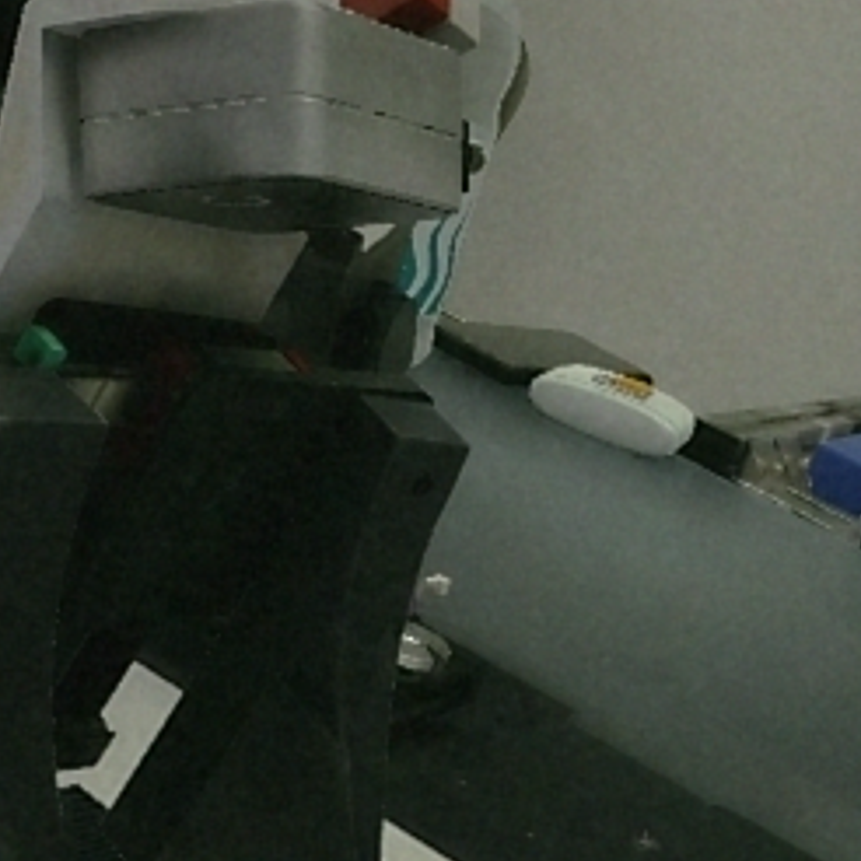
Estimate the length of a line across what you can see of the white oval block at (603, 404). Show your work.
True size: about 8.8 cm
Opposite edges: (536, 379), (689, 437)
Size in the image = sqrt((689 - 536)^2 + (437 - 379)^2) = 164 px
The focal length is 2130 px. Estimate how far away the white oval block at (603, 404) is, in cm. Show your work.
Distance = focal length * true size / size in the image = 2130 * 8.8 / 164 = 114.3 cm
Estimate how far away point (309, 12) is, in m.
0.280
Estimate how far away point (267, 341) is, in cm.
34.9
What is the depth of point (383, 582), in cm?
36.4
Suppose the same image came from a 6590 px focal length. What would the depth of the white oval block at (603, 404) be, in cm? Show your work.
Distance = focal length * true size / size in the image = 6590 * 8.8 / 164 = 353.6 cm
